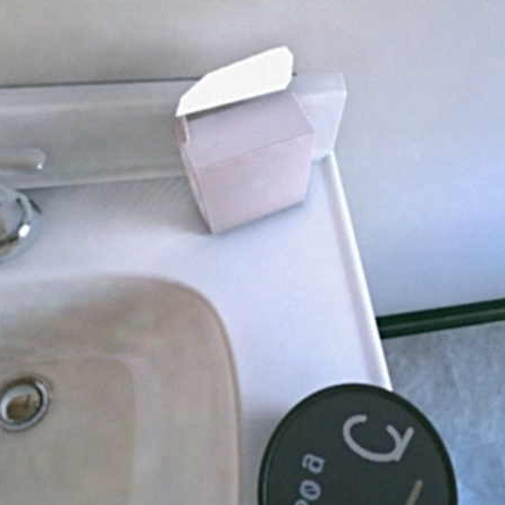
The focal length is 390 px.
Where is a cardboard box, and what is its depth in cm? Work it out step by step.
Pixel: (242, 187)
Edges: (224, 66), (270, 213)
Size in the image = √((270 - 224)² + (213 - 66)²) = 154 px
True size ≈ 11.3 cm
Depth = focal length · true size / size in the image = 390 · 11.3 / 154 = 28.6 cm
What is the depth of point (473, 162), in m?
0.447
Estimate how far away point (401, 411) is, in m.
0.158
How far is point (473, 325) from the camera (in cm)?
116.1
